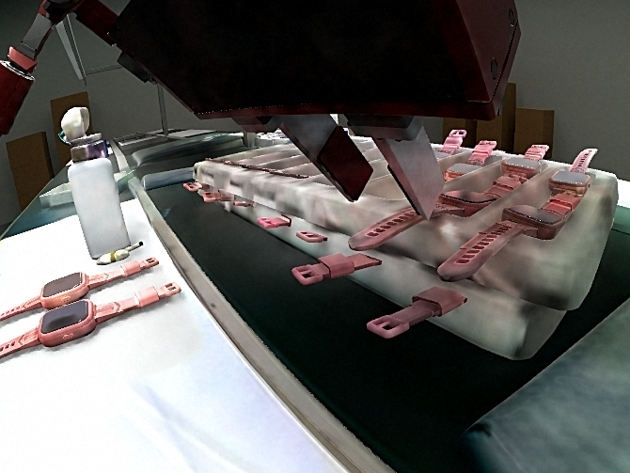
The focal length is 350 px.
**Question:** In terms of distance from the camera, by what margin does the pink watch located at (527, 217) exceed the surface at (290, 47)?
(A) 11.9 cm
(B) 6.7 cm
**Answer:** A

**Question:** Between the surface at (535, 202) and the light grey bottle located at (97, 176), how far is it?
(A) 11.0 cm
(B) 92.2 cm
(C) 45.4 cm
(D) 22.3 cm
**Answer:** C

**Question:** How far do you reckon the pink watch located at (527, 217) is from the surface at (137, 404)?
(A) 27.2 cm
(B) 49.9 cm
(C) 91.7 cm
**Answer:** A

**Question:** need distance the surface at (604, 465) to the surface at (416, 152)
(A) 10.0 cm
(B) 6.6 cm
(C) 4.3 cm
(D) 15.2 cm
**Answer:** D

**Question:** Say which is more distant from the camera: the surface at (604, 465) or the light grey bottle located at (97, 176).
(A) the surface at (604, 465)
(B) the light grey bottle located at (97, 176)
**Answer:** B

